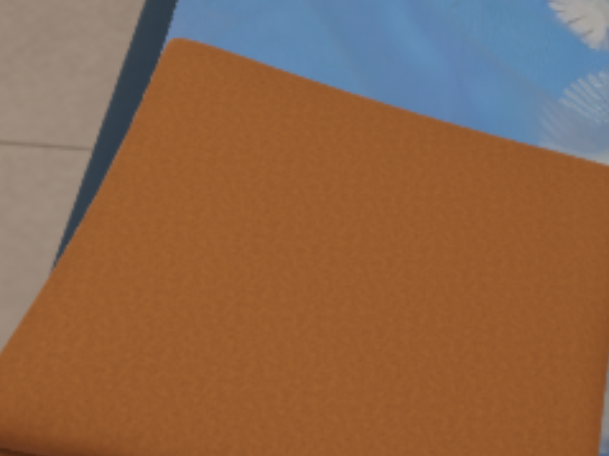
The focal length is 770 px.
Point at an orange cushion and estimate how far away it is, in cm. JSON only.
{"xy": [279, 365], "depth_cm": 59.5}
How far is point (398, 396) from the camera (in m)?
0.598
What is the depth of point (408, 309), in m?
0.632
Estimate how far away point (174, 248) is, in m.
0.626
